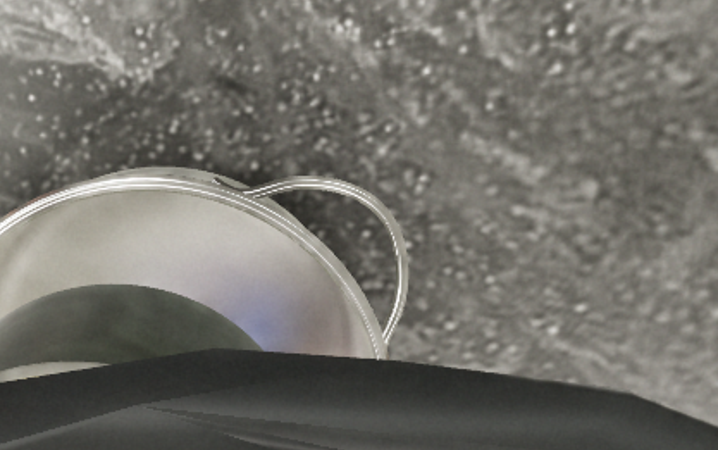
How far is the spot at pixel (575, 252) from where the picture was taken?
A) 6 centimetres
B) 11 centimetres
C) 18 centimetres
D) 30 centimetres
D) 30 centimetres
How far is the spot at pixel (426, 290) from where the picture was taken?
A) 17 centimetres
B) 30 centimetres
B) 30 centimetres
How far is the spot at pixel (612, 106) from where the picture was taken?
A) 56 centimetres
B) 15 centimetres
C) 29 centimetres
C) 29 centimetres
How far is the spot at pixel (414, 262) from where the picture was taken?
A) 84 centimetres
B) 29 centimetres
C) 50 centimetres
B) 29 centimetres
